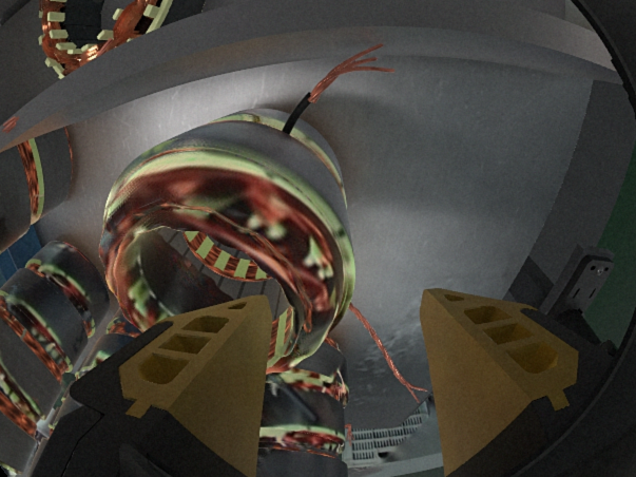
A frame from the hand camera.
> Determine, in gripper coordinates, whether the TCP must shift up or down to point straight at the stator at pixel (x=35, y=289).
Move down.
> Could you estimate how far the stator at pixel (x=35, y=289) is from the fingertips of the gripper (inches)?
Something like 11.0 in.
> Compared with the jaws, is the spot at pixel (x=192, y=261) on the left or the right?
Left.
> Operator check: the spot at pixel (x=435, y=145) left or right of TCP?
Easy: right.
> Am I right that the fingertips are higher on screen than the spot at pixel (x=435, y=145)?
No.
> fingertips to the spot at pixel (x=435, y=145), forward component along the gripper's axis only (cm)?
11.7 cm forward.
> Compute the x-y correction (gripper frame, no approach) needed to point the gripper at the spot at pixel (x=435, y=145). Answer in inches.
It's 2.6 in right and 1.3 in up.
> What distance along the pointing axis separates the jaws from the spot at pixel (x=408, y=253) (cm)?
11.8 cm from the fingertips.
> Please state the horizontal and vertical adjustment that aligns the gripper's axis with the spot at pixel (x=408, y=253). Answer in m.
It's 0.058 m right and 0.058 m down.
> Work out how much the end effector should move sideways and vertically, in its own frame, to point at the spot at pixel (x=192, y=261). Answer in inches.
Move 3.2 in left and 0.6 in down.
